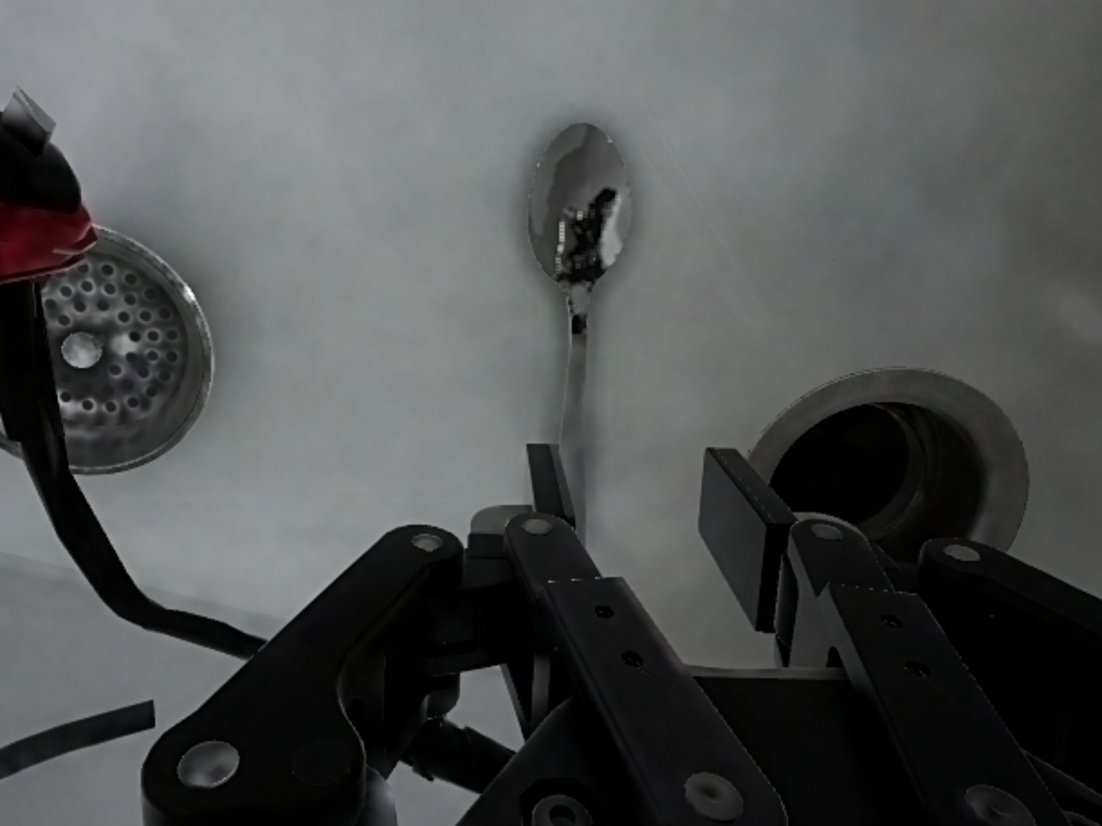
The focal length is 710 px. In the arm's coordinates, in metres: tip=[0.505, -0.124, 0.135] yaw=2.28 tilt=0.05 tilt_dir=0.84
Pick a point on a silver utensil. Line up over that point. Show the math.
Silver utensil: at (572, 166)
Where the gripper would land: (573, 369)
Gap right in the image ≈ -0.003 m
Gap up in the image ≈ 0.069 m
Image right, in the arm's axes = (cos(yaw), sin(yaw)) = (cos(2.28), sin(2.28)) = (-0.651, 0.759)
Image up, in the arm's axes = (-sin(yaw), cos(yaw)) = (-0.759, -0.651)
Move = gap right × image right + gap up × image up = -0.003 × (-0.651, 0.759) + 0.069 × (-0.759, -0.651) = (-0.050, -0.047) m
Goal = tip + move = (0.505, -0.124) + (-0.050, -0.047) = (0.455, -0.171) m
Length of the move = √((-0.050)² + (-0.047)²) = 0.069 m
Lined up before moving (within 0.02 m)? 0.069 ≥ 0.02, so no
